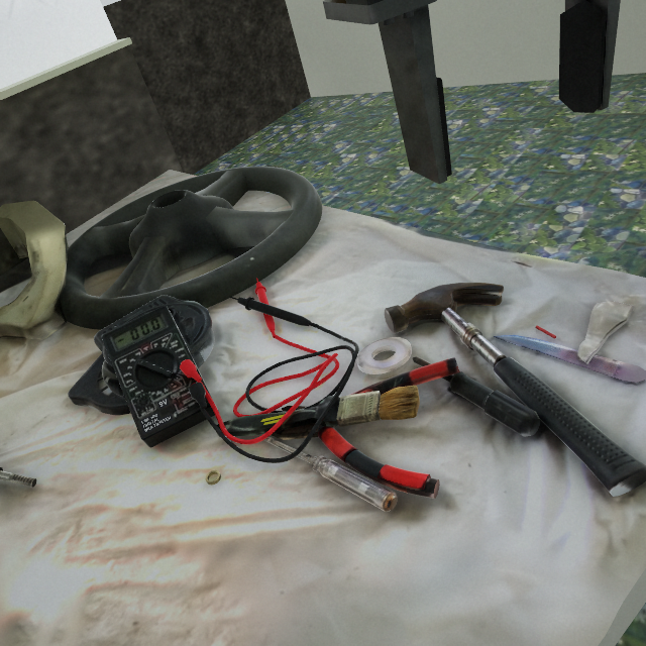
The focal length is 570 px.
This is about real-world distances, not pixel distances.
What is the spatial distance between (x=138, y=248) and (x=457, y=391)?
49.7 centimetres

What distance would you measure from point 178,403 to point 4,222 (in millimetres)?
606

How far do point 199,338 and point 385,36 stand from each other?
1.270 ft

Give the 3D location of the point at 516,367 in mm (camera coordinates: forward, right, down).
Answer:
(446, 152, 35)

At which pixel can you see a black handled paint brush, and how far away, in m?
[396,401], 0.443 m

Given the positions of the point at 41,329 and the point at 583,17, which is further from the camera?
the point at 41,329

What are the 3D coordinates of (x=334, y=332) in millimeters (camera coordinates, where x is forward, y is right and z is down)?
(566, 12, 10)

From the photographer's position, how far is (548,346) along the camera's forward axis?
474 millimetres

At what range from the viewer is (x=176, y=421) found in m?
0.49

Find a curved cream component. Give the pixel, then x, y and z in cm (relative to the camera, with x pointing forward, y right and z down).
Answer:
(38,308), at (71.5, -35.7, -1.8)

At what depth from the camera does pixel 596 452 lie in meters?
0.37

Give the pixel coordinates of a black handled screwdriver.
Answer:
(526,417)

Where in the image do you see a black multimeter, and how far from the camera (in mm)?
(132, 350), 533 mm

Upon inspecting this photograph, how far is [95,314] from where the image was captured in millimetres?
691

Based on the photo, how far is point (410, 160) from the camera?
10.14 inches

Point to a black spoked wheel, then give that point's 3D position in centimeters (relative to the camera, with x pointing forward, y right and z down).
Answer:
(143, 229), at (79.0, -24.9, -13.0)

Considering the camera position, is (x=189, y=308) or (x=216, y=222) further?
(x=216, y=222)

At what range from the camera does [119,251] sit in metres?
0.86

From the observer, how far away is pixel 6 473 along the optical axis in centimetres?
50.3

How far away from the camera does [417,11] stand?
0.20m

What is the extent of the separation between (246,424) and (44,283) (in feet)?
1.41

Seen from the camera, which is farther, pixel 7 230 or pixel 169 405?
pixel 7 230
